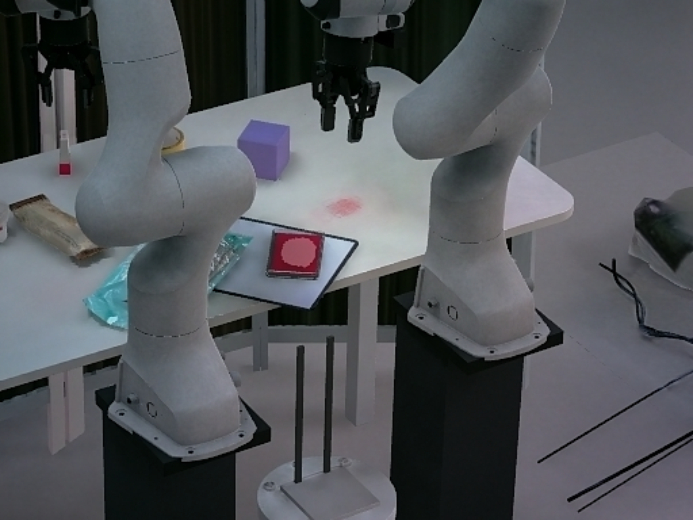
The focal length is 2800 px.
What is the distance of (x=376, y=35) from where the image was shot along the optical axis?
429.7 cm

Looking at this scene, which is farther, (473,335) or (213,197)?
(473,335)

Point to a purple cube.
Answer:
[274,152]

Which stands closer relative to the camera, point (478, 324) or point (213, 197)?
point (213, 197)

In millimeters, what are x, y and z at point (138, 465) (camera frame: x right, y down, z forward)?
(-292, 288, 3936)

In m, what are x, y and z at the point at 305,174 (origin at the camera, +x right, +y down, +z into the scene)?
(-0.067, -0.139, 4.540)

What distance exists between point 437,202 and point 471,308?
16.1 centimetres

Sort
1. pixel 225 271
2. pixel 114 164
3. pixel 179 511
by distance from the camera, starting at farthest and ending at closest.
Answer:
pixel 225 271, pixel 179 511, pixel 114 164

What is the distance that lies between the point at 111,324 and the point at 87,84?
1.411 ft

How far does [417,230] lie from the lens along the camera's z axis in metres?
4.397

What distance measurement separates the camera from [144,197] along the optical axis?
3.712 meters

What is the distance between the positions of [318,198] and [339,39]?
13.31 inches

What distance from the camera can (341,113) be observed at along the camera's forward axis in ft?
15.475

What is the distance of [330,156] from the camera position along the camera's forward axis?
15.061 ft

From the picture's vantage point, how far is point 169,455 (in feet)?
12.577

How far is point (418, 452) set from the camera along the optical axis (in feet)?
14.052

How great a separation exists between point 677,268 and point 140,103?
212.1 centimetres

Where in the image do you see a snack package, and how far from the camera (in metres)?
(34, 207), 4.364 metres

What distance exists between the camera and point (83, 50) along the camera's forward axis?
4326 millimetres
